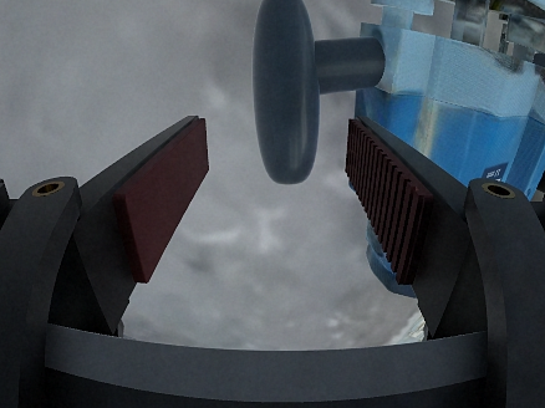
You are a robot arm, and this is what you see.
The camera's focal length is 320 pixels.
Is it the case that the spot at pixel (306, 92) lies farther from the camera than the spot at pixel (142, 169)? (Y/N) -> Y.
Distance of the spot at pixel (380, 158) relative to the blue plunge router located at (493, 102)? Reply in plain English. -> The vector from the blue plunge router located at (493, 102) to the spot at pixel (380, 158) has a length of 11.7 cm.
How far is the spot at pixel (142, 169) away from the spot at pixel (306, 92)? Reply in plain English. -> In the real scene, the spot at pixel (142, 169) and the spot at pixel (306, 92) are separated by 9.7 cm, point to point.
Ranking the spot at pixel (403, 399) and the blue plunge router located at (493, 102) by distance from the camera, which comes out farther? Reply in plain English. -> As for the spot at pixel (403, 399) and the blue plunge router located at (493, 102), the farther away is the blue plunge router located at (493, 102).
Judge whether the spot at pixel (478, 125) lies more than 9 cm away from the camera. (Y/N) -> Y.
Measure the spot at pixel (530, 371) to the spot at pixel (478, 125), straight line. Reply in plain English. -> The distance from the spot at pixel (530, 371) to the spot at pixel (478, 125) is 17.3 cm.
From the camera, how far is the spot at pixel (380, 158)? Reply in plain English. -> The spot at pixel (380, 158) lies at roughly 7.9 cm from the camera.
